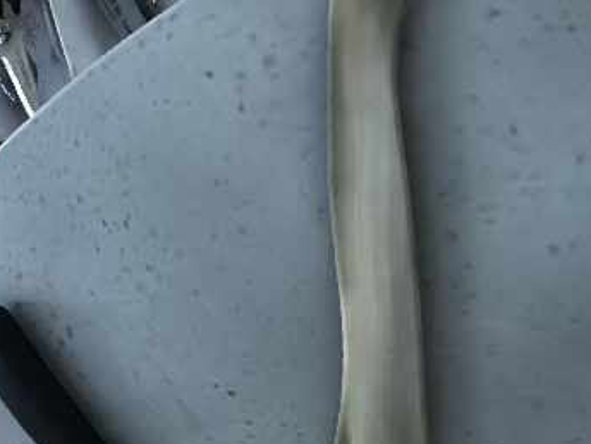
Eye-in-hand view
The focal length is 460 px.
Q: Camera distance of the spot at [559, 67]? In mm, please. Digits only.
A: 111
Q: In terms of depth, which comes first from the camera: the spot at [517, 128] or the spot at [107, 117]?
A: spot at [517, 128]
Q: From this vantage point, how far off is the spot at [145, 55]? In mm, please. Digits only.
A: 138
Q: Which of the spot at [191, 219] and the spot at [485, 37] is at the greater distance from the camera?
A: spot at [191, 219]
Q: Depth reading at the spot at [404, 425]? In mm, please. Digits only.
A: 134
